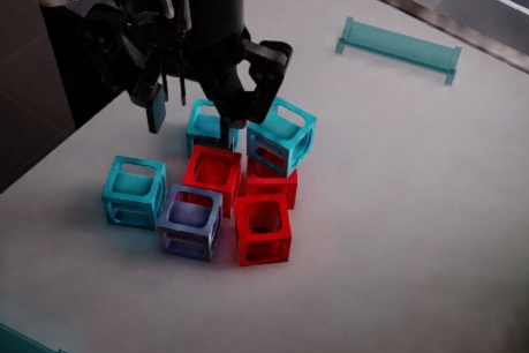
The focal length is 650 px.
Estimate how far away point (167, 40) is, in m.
0.376
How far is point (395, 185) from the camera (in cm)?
64.6
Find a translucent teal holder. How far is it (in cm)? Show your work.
Pixel: (413, 47)
Edges: (342, 35), (455, 66)
Size in pixels = sqrt((455 - 342)^2 + (66 - 35)^2) = 117 px
True size ≈ 13.5 cm
Depth = focal length * true size / size in pixels = 650 * 13.5 / 117 = 75.0 cm
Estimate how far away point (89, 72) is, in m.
0.917
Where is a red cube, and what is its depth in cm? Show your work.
Pixel: (270, 216)
Edges: (259, 196), (266, 264)
Size in pixels = sqrt((266 - 259)^2 + (264 - 196)^2) = 68 px
True size ≈ 6.2 cm
Depth = focal length * true size / size in pixels = 650 * 6.2 / 68 = 59.3 cm
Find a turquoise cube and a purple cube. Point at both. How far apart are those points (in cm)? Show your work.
Turquoise cube: pixel (270, 136), depth ≈ 55.5 cm
Purple cube: pixel (172, 218), depth ≈ 56.0 cm
Difference in the image plane ≈ 11.0 cm
Depth difference = 56.0 - 55.5 = 0.5 cm
Total distance = sqrt(difference in the image plane^2 + depth difference^2) = sqrt(11.0^2 + 0.5^2) = 11.0 cm
